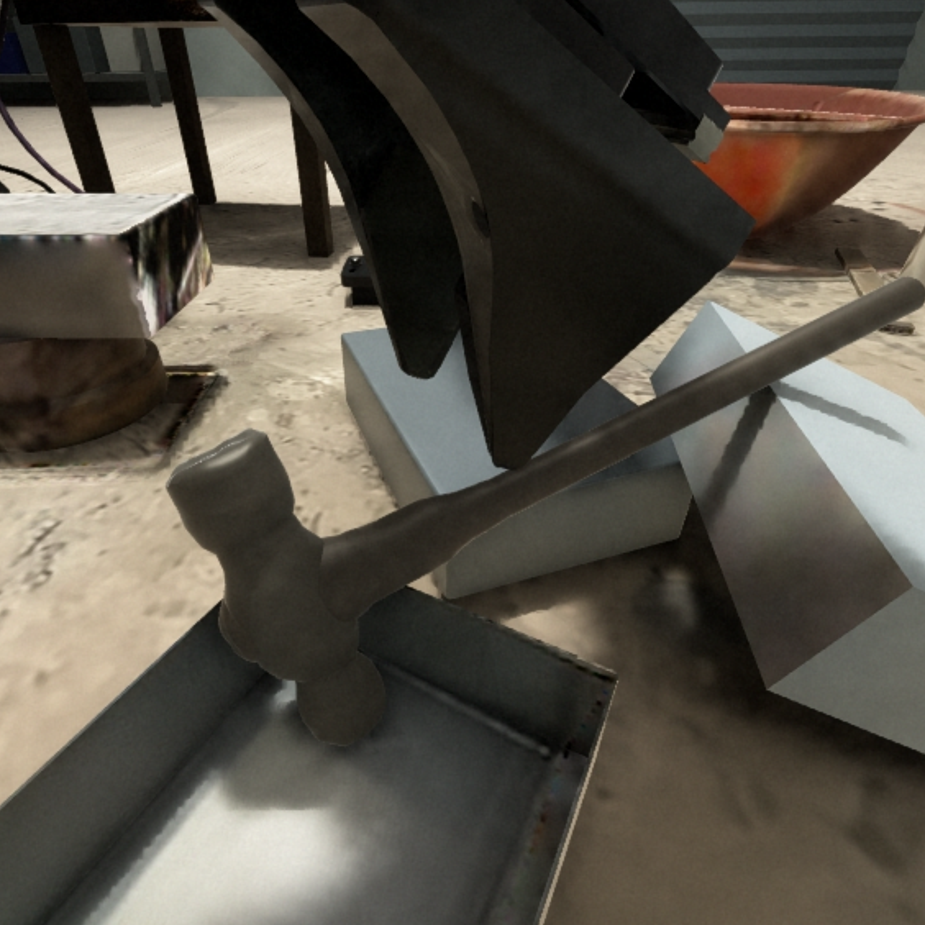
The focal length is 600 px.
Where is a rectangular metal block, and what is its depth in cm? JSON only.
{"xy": [68, 299], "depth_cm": 33.4}
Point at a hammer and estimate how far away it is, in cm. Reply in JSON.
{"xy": [274, 566], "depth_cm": 18.1}
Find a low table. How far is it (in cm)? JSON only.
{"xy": [53, 9], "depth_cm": 59.5}
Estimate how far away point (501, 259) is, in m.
0.117
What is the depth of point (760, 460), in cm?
22.0
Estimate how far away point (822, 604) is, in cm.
17.0
